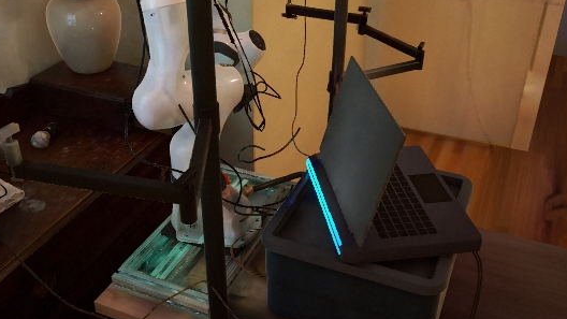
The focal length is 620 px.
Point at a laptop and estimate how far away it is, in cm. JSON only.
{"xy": [383, 183], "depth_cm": 105.6}
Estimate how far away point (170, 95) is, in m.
1.266
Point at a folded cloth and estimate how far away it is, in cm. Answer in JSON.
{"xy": [4, 204], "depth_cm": 158.0}
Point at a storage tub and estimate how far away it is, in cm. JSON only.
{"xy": [372, 314], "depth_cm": 118.2}
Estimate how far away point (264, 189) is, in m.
1.681
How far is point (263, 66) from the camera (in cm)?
218.3
